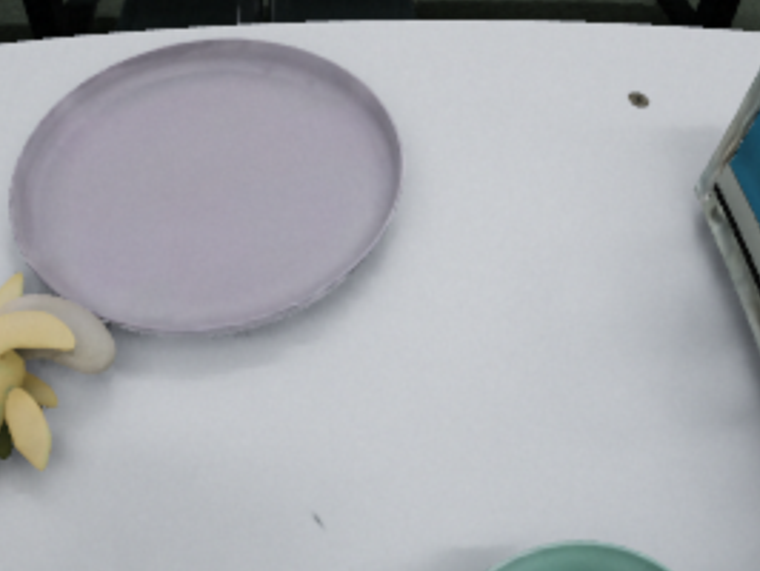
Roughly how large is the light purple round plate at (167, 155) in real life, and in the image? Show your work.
Real span ≈ 27.0 cm
Opposite edges: (11, 187), (402, 187)
Apparent span = 402 - 11 = 391 px
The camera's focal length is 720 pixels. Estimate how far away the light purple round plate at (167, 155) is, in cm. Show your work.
Depth = focal length * real span / apparent span = 720 * 27.0 / 391 = 49.7 cm
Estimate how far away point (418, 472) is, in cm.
35.5
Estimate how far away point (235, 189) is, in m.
0.479
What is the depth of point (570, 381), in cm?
38.7
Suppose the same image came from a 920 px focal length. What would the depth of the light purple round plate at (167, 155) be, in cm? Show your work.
Depth = focal length * real span / apparent span = 920 * 27.0 / 391 = 63.5 cm
